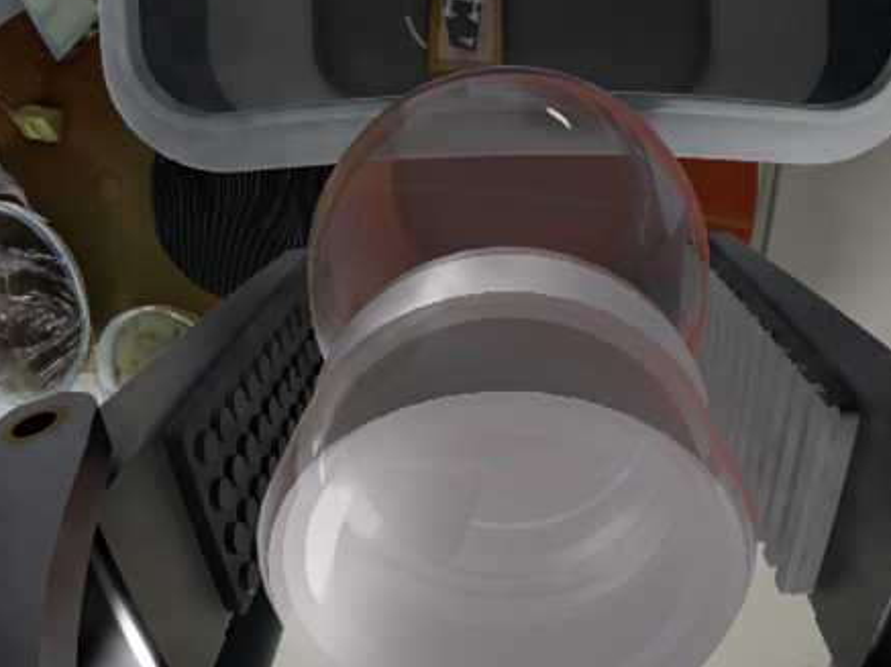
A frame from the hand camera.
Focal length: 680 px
Compared with the fingertips, the small white packet at [459, 13] sits off to the side by 0.029 m to the left.
From the wrist cam's viewpoint, getting the tool on the small white packet at [459, 13] means going up.
The forward distance from the fingertips along the gripper's axis to the small white packet at [459, 13] is 0.333 m.
